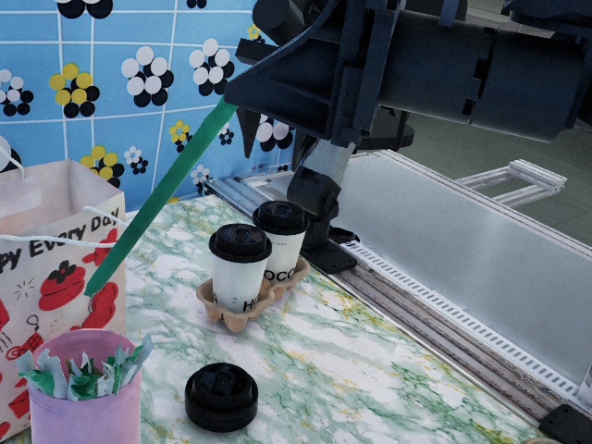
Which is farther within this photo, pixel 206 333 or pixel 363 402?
pixel 206 333

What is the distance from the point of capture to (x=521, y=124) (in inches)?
13.66

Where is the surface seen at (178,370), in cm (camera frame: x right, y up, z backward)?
(-15.6, -19.8, -82.0)

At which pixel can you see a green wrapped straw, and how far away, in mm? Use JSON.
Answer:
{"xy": [178, 169], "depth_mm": 444}

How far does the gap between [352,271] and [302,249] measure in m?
0.102

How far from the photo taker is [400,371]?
879 millimetres

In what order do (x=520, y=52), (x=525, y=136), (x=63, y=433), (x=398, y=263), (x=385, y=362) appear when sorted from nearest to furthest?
(x=520, y=52)
(x=525, y=136)
(x=63, y=433)
(x=385, y=362)
(x=398, y=263)

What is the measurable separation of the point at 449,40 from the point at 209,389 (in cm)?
53.3

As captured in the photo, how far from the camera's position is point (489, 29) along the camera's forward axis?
357 millimetres

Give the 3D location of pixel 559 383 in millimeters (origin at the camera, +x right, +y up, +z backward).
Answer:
(385, -236, -900)

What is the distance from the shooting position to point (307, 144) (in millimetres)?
927

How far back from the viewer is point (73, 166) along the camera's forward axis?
730 millimetres

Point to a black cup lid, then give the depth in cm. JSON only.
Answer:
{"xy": [238, 248], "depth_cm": 84.1}

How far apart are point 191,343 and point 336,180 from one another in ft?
1.288

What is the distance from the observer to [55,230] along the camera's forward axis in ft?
1.982

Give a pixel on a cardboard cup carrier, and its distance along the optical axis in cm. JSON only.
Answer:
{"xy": [303, 265], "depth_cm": 101.7}

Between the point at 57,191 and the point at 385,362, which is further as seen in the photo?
the point at 385,362

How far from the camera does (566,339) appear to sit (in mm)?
1004

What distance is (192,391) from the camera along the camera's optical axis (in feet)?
2.439

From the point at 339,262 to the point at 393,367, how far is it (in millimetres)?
269
